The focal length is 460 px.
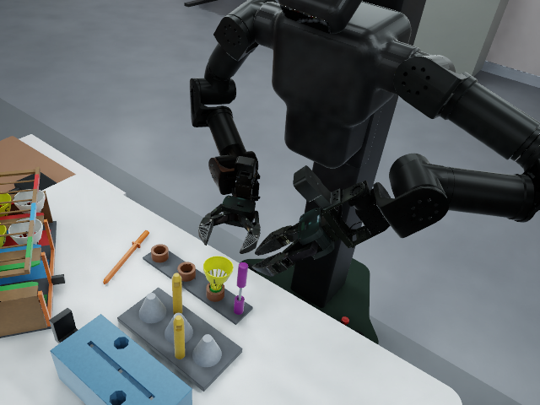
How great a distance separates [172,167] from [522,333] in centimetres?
207.3

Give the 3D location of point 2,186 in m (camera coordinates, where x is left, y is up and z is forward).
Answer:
(1.384, 0.081, 2.362)

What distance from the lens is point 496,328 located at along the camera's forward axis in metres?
2.069

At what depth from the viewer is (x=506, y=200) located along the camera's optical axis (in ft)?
2.463

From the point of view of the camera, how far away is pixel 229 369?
913mm

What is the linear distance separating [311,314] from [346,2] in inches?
25.99

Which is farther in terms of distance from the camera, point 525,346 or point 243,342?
point 525,346

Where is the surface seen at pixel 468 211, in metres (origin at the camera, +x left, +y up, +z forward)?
(-0.337, -0.015, 0.773)

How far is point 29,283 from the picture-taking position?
902mm

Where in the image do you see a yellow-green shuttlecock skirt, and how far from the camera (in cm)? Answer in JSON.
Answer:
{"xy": [224, 266], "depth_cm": 103.0}

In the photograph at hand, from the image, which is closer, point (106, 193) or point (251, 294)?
point (251, 294)

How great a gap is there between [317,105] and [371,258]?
1476mm

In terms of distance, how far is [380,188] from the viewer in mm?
789

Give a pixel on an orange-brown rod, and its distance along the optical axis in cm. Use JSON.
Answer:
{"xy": [143, 237], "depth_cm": 117.4}

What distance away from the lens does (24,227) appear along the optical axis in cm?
101.1

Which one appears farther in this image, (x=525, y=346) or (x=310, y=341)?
(x=525, y=346)

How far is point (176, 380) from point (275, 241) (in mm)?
315

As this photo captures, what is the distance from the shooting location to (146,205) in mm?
2517

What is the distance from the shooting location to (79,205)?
4.170 ft
